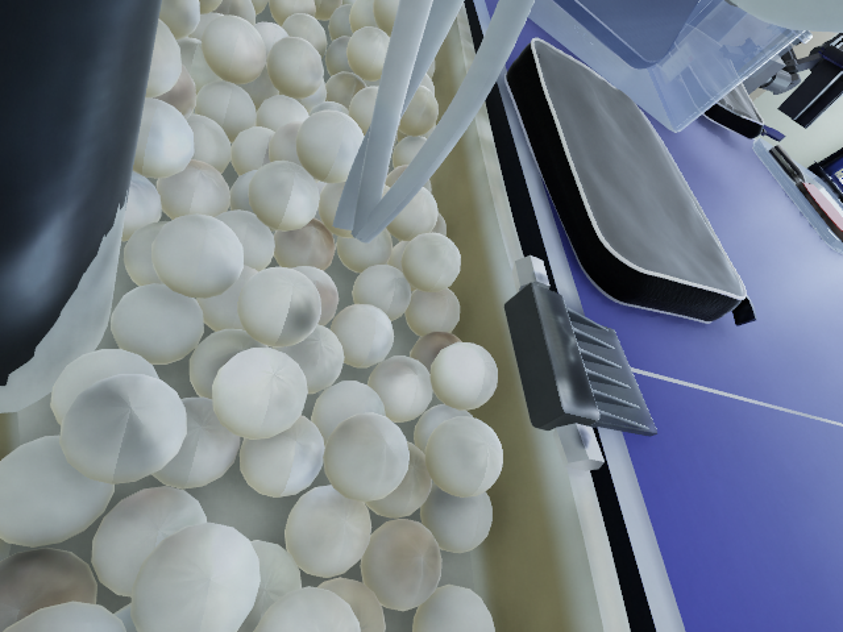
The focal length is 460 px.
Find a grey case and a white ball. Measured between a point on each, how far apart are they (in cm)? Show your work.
Grey case: at (640, 186), depth ≈ 39.0 cm
White ball: at (315, 529), depth ≈ 19.7 cm
Gap in the image plane ≈ 30.4 cm
Depth gap = 39.0 - 19.7 = 19.3 cm
Straight-line distance = √(gap in the image plane² + depth gap²) = √(30.4² + 19.3²) = 36.0 cm
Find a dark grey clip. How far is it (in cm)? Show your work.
Pixel: (586, 360)
Edge pixels: (522, 258), (594, 427)
Size in pixels = √((594 - 522)² + (427 - 258)²) = 184 px
Real size ≈ 10.8 cm
Distance = focal length × real size / size in pixels = 460 × 10.8 / 184 = 27.0 cm
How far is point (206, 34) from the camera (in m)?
0.288
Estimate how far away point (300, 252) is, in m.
0.277
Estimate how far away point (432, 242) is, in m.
0.288
